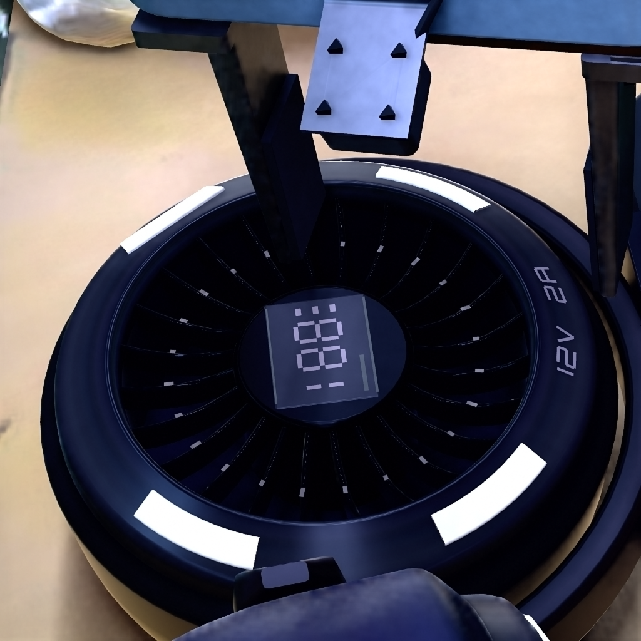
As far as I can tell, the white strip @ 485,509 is 21.1 inches from the camera.
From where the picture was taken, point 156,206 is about 29.4 inches away.
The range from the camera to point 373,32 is 17.7 inches.
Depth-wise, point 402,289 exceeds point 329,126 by 6.1 inches.
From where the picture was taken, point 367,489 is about 23.3 inches away.
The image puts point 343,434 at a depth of 22.2 inches.
